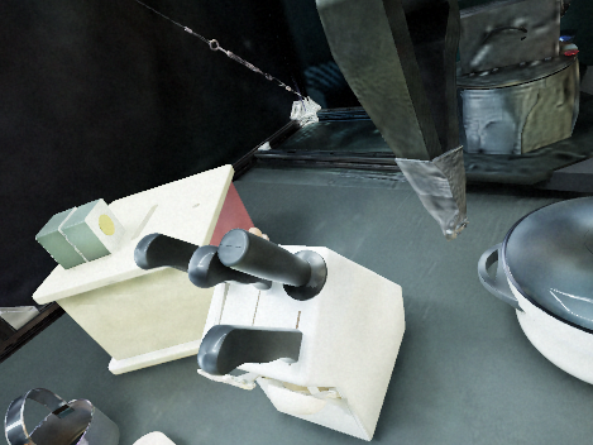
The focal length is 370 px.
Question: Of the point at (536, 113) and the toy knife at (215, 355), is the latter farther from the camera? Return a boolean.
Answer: false

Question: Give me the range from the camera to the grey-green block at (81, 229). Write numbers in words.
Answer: three hundred six millimetres

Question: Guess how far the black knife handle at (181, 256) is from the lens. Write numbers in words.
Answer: one hundred eighty-two millimetres

